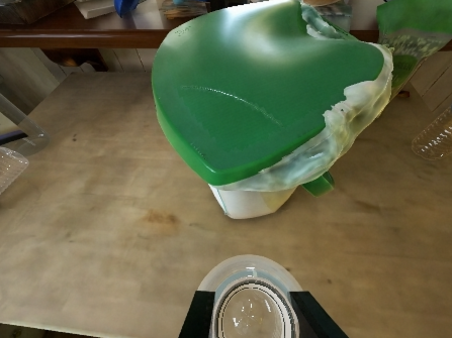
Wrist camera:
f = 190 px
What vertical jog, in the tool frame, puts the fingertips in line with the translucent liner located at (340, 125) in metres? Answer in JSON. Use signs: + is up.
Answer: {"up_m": 0.094}
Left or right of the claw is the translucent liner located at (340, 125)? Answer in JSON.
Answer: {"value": "right"}
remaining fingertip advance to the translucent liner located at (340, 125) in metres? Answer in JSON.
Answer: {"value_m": 0.060}
